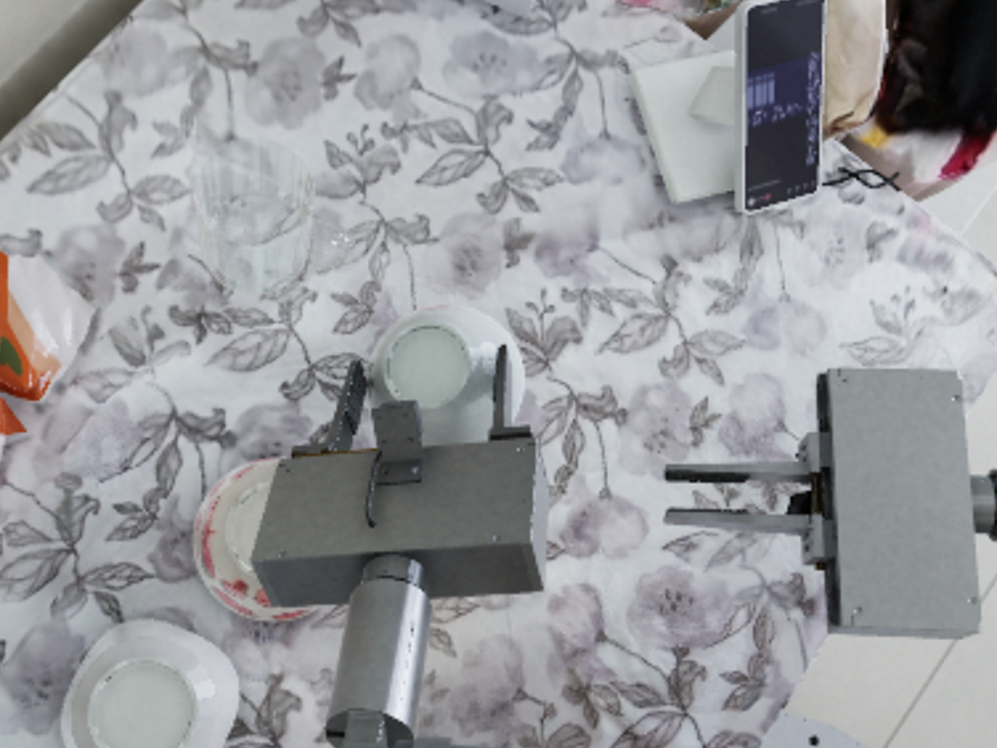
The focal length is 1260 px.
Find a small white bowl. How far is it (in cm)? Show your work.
Pixel: (168, 717)
Endpoints: (76, 672), (222, 745)
Span in the image = sqrt((222 - 76)**2 + (745 - 672)**2) = 163 px
Real span ~ 10.6 cm
Distance from the camera = focal length * real span / span in the image = 1260 * 10.6 / 163 = 81.9 cm
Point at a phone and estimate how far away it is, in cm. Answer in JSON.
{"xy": [772, 57], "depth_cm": 93.9}
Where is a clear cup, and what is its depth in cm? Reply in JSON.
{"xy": [279, 200], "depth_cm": 94.1}
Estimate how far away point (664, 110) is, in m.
1.01
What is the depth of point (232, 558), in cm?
83.3
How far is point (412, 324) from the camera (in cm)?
85.6
